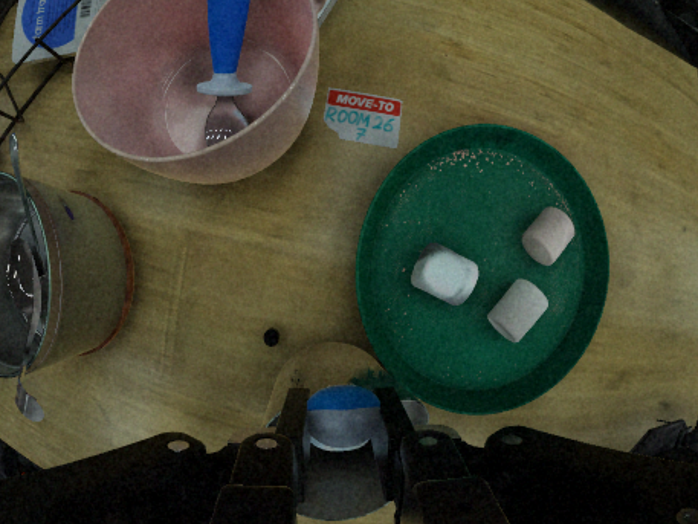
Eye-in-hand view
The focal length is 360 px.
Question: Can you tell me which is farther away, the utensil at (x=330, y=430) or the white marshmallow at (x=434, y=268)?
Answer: Of the utensil at (x=330, y=430) and the white marshmallow at (x=434, y=268), the more remote from the camera is the white marshmallow.

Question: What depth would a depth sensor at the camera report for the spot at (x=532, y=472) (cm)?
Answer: In this image, the depth of the spot at (x=532, y=472) is roughly 5.8 centimetres.

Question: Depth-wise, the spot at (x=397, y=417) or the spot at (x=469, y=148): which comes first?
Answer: Looking at the spot at (x=397, y=417) and the spot at (x=469, y=148), the camera sits closer to the spot at (x=397, y=417).

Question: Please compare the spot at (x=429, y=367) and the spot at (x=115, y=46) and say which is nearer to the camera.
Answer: Of the spot at (x=115, y=46) and the spot at (x=429, y=367), the one nearer the lens is the spot at (x=115, y=46).

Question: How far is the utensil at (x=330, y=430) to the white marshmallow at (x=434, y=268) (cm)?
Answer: Taking depth into account, the utensil at (x=330, y=430) and the white marshmallow at (x=434, y=268) are 11.9 centimetres apart.

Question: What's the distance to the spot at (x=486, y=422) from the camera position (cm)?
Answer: Measured from the camera, the spot at (x=486, y=422) is 22.7 centimetres away.

